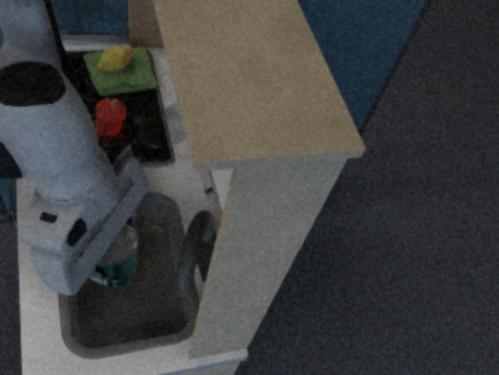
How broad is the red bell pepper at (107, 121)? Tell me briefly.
To grasp the red bell pepper at (107, 121), the gripper must open about 1.8 inches.
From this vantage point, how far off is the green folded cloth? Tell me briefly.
The green folded cloth sits 35.4 inches from the camera.
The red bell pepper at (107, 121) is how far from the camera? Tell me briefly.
In this image, the depth of the red bell pepper at (107, 121) is roughly 31.4 inches.
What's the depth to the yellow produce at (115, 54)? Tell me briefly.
The distance from the camera to the yellow produce at (115, 54) is 34.3 inches.
